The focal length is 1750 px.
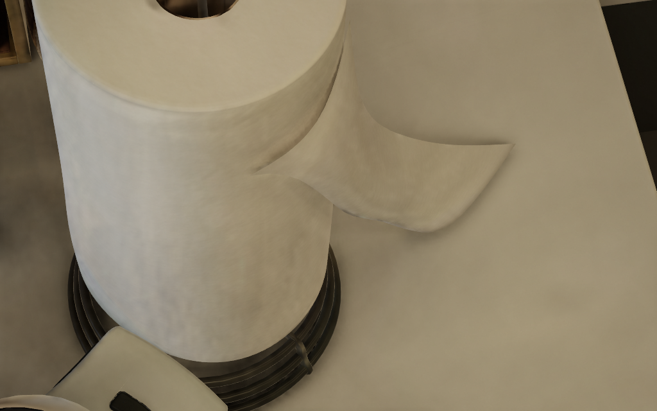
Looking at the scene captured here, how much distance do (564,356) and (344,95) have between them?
1.023ft

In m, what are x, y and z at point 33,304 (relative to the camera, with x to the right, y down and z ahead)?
(-0.184, 0.062, 1.089)

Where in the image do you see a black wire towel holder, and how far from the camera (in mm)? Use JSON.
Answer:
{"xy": [323, 327], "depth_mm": 1069}

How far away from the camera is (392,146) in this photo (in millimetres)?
985

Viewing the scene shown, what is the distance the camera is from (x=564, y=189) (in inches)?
45.01

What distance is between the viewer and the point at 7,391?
1060 millimetres

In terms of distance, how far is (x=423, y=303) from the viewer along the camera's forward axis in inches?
43.28

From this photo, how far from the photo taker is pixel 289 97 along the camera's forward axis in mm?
802

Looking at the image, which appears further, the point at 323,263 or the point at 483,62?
the point at 483,62

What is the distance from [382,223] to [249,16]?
0.340 m

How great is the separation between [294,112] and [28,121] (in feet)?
1.251

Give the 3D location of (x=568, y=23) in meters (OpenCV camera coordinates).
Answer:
(0.166, -0.126, 1.207)

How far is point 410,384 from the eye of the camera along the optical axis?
3.518 ft

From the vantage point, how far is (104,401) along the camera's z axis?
74.1 cm

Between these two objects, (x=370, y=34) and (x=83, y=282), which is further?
(x=370, y=34)

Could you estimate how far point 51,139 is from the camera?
1147 millimetres

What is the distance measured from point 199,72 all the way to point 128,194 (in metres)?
0.098
